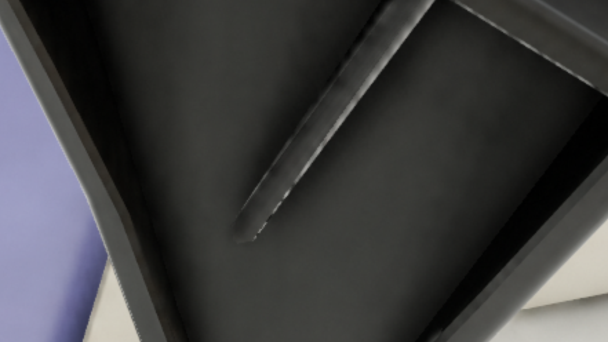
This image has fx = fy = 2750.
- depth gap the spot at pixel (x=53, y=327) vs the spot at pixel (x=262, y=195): 154 millimeters
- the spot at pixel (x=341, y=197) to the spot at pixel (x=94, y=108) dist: 24 millimeters
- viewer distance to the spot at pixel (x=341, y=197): 247 millimeters
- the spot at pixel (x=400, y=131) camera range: 241 millimeters
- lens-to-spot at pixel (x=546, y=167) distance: 239 millimeters
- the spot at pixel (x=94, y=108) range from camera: 244 millimeters
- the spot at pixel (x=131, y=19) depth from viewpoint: 243 millimeters
